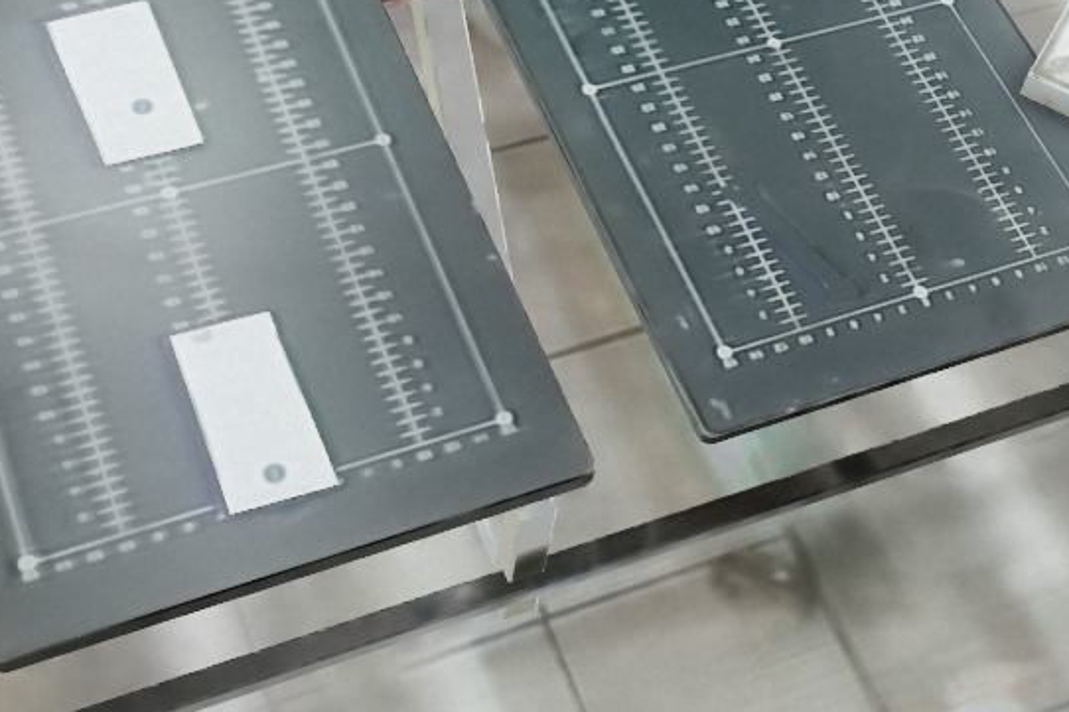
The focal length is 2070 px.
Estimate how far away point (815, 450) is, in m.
2.380
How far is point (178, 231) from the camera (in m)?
1.452
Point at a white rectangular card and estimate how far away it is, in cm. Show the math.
Location: (281, 462)
Edges: (201, 428), (301, 394)
Span in pixels = √((301 - 201)² + (428 - 394)²) = 106 px
Physical span ≈ 6.9 cm
Distance = focal length · physical span / span in pixels = 2070 · 6.9 / 106 = 134.7 cm
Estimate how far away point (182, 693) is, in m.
2.008
